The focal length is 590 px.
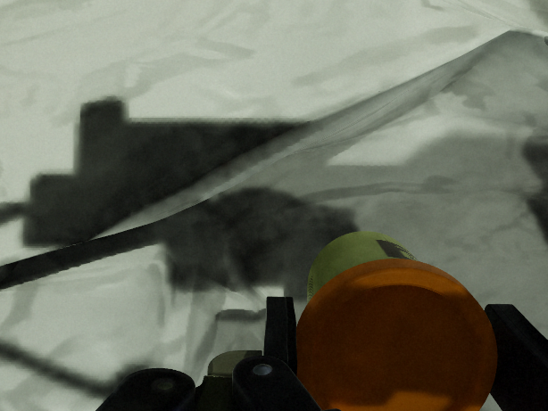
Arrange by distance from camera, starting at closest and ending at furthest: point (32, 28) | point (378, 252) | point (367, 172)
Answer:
1. point (32, 28)
2. point (378, 252)
3. point (367, 172)

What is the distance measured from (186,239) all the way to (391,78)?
3.96 inches

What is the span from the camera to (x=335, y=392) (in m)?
0.154

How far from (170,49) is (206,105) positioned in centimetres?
1.5

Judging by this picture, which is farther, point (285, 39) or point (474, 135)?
point (474, 135)

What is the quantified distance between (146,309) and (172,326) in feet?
0.042

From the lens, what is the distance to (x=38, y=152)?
122mm

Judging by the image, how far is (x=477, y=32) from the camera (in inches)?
5.07

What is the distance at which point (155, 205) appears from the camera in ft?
0.398

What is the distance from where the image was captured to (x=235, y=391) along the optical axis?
11.5 centimetres

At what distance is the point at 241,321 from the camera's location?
22.1cm

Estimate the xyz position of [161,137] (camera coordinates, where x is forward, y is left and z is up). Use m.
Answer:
(0.118, 0.022, 0.014)

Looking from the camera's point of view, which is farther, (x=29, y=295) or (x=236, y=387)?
(x=29, y=295)

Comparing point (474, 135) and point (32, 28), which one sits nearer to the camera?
point (32, 28)

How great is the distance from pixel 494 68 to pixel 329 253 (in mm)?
72

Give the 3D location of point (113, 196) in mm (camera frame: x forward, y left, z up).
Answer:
(118, 32, 2)

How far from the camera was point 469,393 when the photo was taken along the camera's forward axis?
151mm

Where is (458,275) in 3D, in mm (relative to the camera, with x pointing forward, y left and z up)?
(228, -70, -27)

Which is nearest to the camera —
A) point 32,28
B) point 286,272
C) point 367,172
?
point 32,28

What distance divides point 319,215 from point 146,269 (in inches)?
2.62

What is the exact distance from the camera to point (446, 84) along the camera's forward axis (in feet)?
0.548

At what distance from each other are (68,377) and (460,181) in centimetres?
14.1

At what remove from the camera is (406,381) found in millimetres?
153
